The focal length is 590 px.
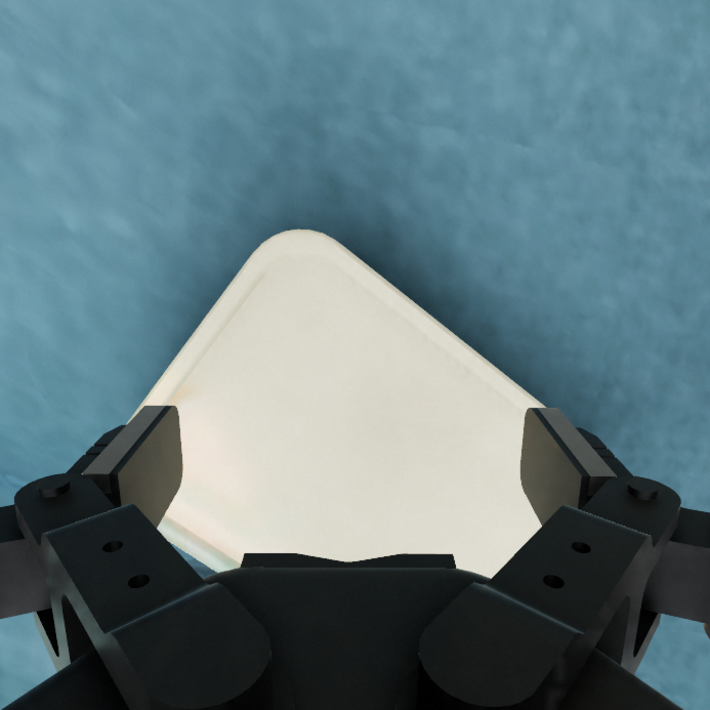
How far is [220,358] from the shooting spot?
225 mm

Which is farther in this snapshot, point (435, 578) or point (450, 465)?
point (450, 465)

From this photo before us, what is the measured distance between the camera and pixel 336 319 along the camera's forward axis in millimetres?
221

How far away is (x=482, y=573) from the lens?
0.254 meters

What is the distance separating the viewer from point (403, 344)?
22.4 centimetres

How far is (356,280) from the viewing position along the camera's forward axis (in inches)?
8.44

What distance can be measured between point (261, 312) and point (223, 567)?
109 millimetres

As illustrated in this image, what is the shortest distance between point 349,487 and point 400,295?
0.270 feet

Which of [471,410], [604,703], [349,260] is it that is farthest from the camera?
[471,410]

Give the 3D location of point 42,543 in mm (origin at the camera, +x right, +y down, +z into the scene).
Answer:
(-44, 26, 84)

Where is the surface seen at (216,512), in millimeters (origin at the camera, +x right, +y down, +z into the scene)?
(-57, 65, 244)

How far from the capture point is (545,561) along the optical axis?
0.075 metres

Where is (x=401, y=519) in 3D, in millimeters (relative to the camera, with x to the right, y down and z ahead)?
(19, 69, 246)

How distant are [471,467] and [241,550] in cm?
10.2

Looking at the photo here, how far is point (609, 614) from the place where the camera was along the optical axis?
0.233ft

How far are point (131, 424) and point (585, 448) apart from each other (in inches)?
3.80

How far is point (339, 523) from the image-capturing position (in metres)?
0.246

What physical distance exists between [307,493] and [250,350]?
6.4cm

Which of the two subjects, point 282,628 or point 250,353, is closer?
point 282,628

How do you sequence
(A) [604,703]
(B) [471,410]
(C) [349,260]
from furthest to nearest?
1. (B) [471,410]
2. (C) [349,260]
3. (A) [604,703]

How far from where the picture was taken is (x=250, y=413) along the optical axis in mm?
232

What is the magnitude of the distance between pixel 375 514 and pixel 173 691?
0.197 m

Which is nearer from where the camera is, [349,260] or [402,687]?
[402,687]
